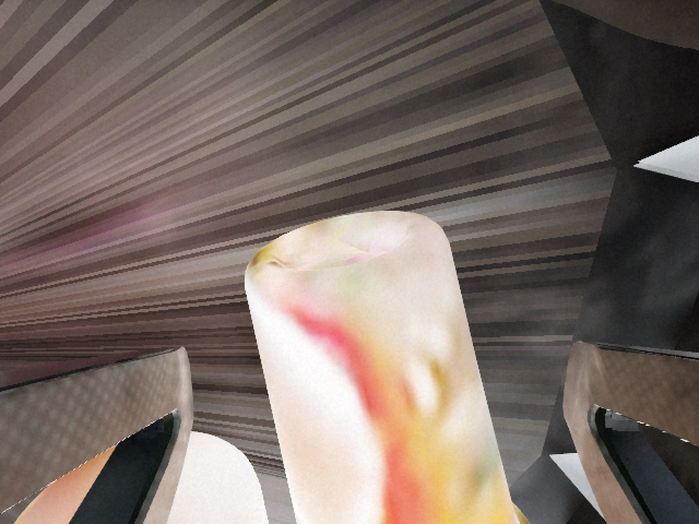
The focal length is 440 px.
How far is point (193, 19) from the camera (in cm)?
7.1
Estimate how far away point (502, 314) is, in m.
0.117
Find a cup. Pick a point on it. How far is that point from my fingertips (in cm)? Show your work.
Where the fingertips would meet: at (384, 390), depth ~ 7.6 cm
Cup: at (394, 411), depth ~ 6.4 cm
Forward = object depth - fingertip depth = 6.4 - 7.6 = -1.2 cm
Right of the fingertips ~ 0.1 cm
Down from the fingertips ~ 0.0 cm
Total distance = sqrt(forward**2 + right**2 + down**2) = sqrt((-1.2)**2 + 0.1**2 + 0.0**2) = 1.2 cm
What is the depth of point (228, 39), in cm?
7.4
